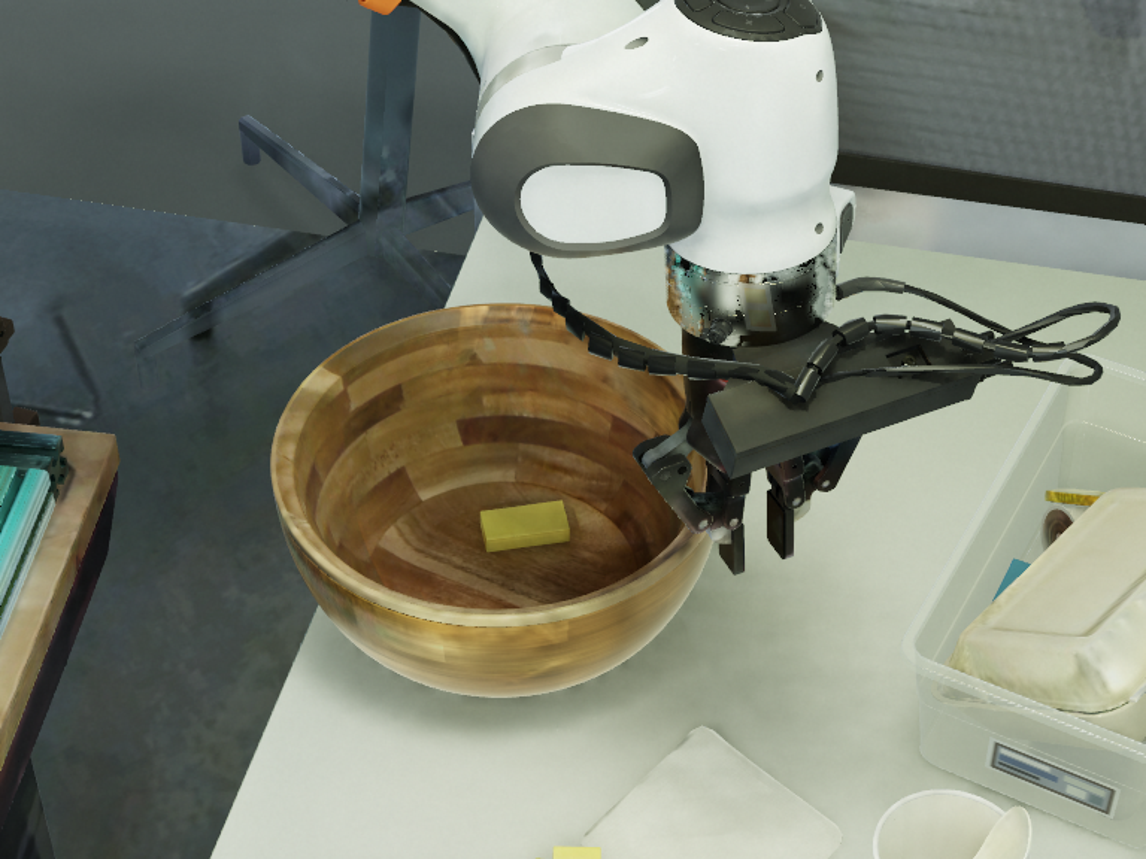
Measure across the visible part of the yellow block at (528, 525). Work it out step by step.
Real size ≈ 6.2 cm
Edges: (482, 531), (568, 520)
Size in pixels = √((568 − 482)² + (531 − 520)²) = 87 px
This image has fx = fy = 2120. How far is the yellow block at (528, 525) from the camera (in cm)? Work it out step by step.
Depth = focal length × real size / size in pixels = 2120 × 6.2 / 87 = 151.1 cm
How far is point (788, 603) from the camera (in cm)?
149.5
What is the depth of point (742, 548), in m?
1.197
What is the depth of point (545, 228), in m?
1.018
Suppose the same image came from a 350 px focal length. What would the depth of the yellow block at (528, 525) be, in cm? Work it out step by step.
Depth = focal length × real size / size in pixels = 350 × 6.2 / 87 = 24.9 cm
